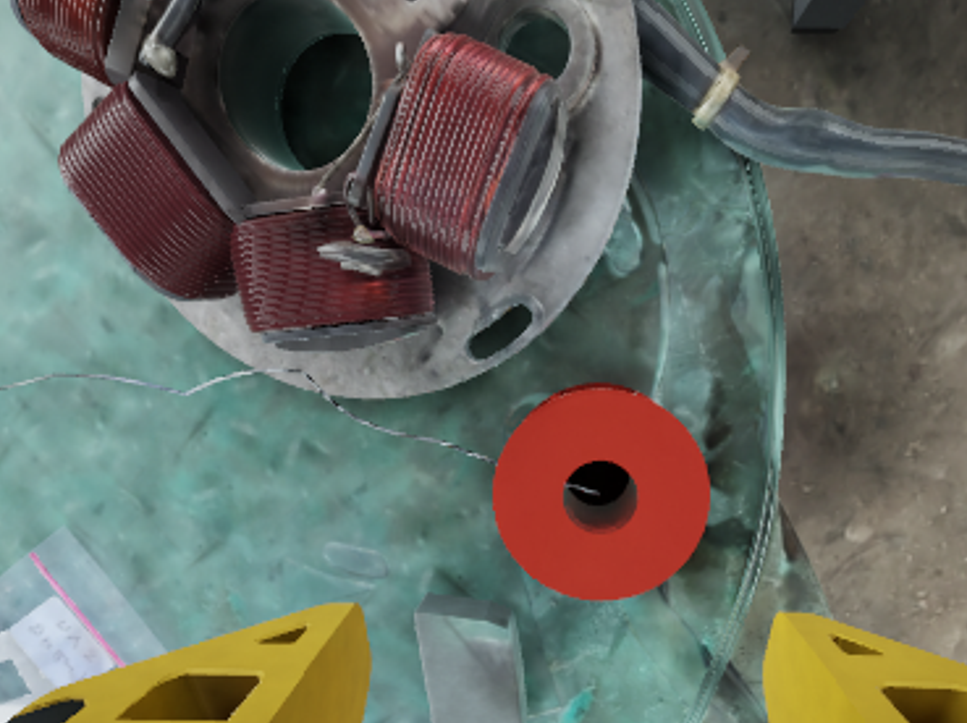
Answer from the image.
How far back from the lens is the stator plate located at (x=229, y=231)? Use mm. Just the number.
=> 125
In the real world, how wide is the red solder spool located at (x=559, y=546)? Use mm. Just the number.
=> 46
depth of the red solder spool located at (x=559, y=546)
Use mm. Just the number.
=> 142
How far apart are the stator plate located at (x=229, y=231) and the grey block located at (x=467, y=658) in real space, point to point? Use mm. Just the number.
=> 106
